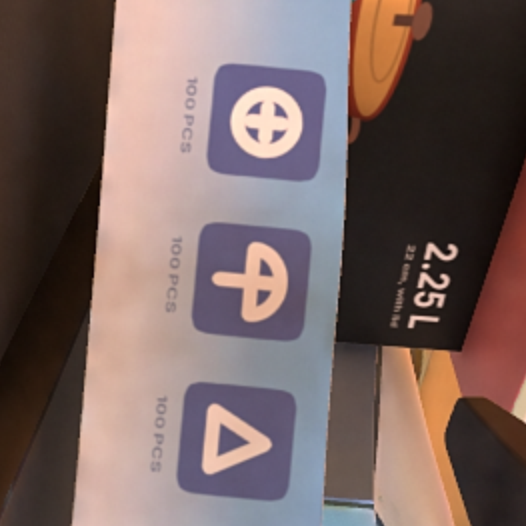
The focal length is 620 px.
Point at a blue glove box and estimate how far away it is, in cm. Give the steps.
Position in the image: (251, 303)
Edges: (96, 249), (339, 270)
Span in pixels = √((339 - 96)² + (270 - 249)²) = 244 px
True span ≈ 5.9 cm
Depth = focal length · true span / span in pixels = 620 · 5.9 / 244 = 15.0 cm
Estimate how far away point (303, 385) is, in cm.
15.1
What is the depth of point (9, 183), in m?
0.160
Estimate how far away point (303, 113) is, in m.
0.152
